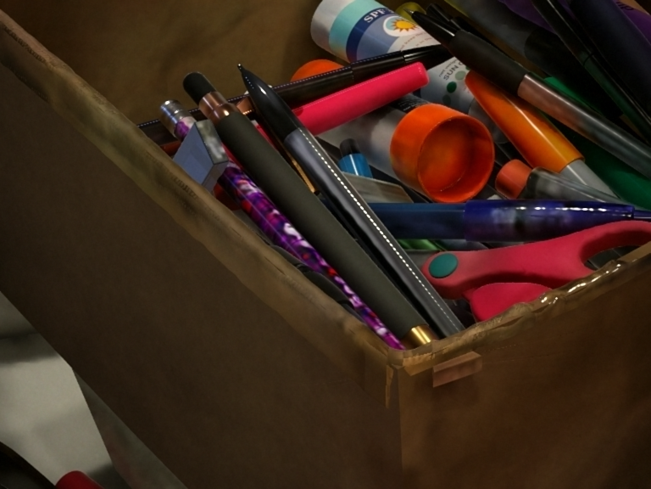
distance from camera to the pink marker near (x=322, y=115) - 68.0 cm
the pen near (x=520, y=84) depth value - 66.1 cm
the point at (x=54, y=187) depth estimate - 64.0 cm
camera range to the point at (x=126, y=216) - 60.6 cm
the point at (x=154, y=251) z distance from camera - 59.9 cm
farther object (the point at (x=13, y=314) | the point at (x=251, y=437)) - the point at (x=13, y=314)
